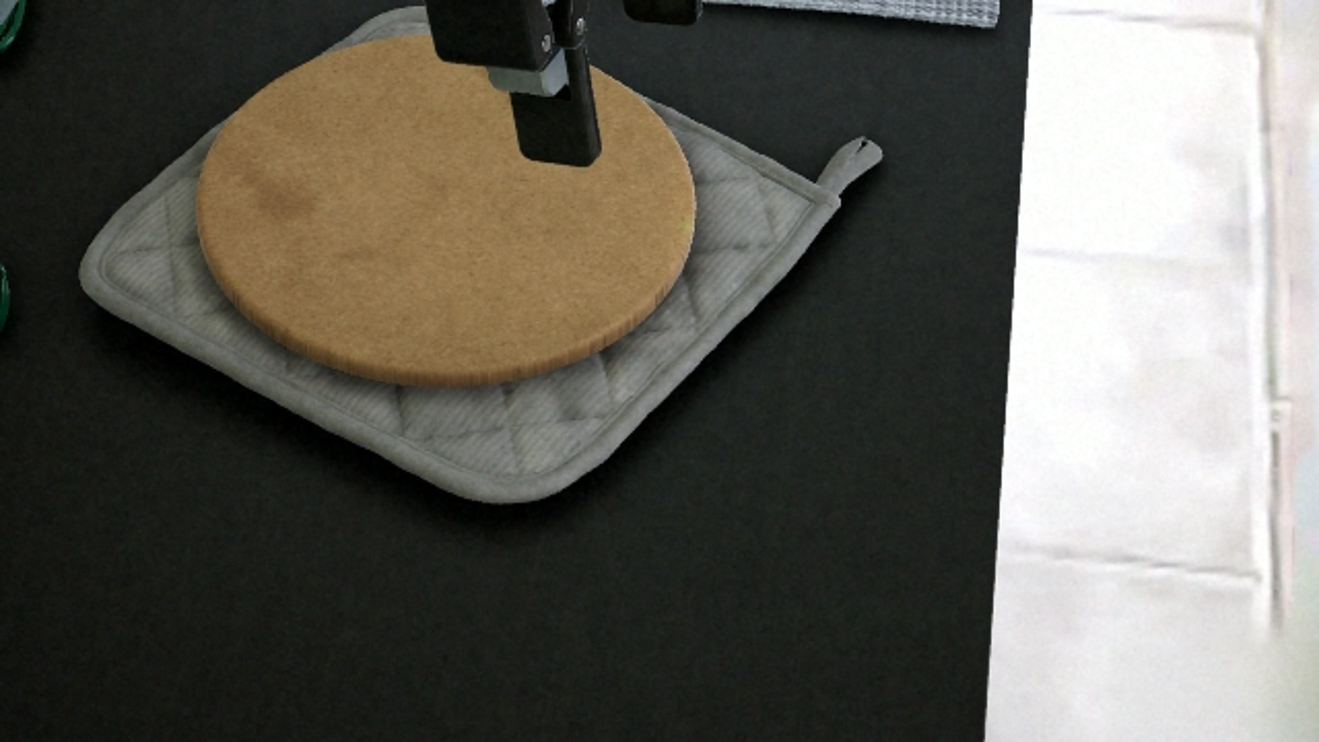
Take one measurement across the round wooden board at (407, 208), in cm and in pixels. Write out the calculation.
True size ~ 18.2 cm
Edge pixels: (202, 170), (684, 261)
Size in pixels = sqrt((684 - 202)**2 + (261 - 170)**2) = 491 px
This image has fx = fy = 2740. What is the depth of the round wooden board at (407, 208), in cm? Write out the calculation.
Distance from the camera = focal length * true size / size in pixels = 2740 * 18.2 / 491 = 101.6 cm
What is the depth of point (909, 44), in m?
1.113
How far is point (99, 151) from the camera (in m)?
1.059
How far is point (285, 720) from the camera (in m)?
0.868
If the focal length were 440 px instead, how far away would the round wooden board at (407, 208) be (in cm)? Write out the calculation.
Distance from the camera = focal length * true size / size in pixels = 440 * 18.2 / 491 = 16.3 cm
